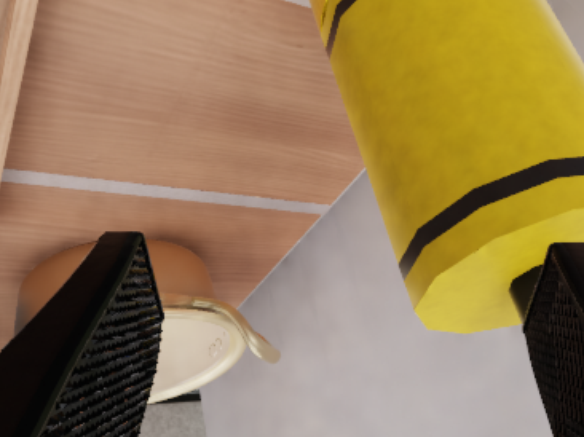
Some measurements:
The real-world distance between pixel x=295, y=114 and the yellow cylinder at x=452, y=11 is approximately 7.4in.
The camera is separated from the yellow cylinder at x=452, y=11 by 8.2in.
The distance between the camera and pixel x=520, y=299 comes out to 7.8in.
Checking pixel x=56, y=40 against pixel x=512, y=219, the farther from the camera turns out to be pixel x=56, y=40.
The distance from the camera to pixel x=295, y=114 is 15.4in.
From where the picture was taken, pixel x=556, y=396 is about 4.0in away.
Between pixel x=40, y=330 and pixel x=181, y=299, the object deeper in the scene is pixel x=181, y=299.
